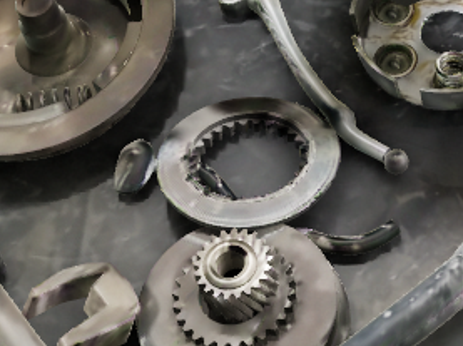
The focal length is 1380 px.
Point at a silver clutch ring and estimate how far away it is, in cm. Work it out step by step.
Pixel: (313, 139)
Endpoints: (157, 164), (339, 164)
Size in pixels = 339 - 157 = 182 px
Actual size ≈ 9.5 cm
Depth = focal length * actual size / size in pixels = 1380 * 9.5 / 182 = 72.0 cm
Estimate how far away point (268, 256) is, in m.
0.65
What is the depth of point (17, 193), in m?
0.74
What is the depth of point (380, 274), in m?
0.70
